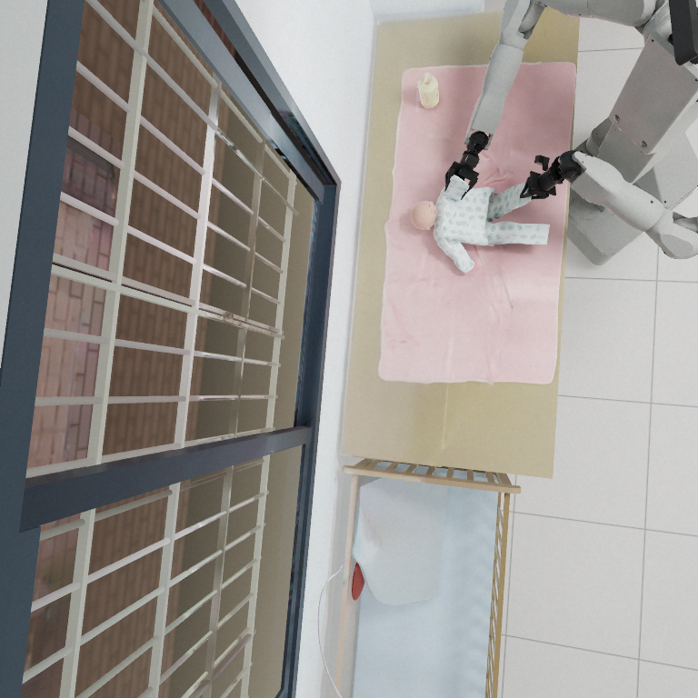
Straight-line distance, the white bedding seen at (394,529) to the white patterned baby clothes seen at (475,204)?
=> About 134 centimetres
Straight-line distance, point (436,343) to point (387,224)?
=> About 52 centimetres
Straight-line distance, point (637,166) to point (366,599)?
=> About 207 centimetres
Straight-line distance, point (564,195) to point (457,527)?
=> About 143 centimetres
camera distance: point (366,599) less than point (637,166)?
=> No
Point (436,343) — depth?
=> About 206 centimetres
Find the depth of the white patterned baby clothes seen at (475,204).
=> About 200 centimetres
From the camera's point of view, is point (457,527) or point (564,195) farther away?
=> Point (457,527)
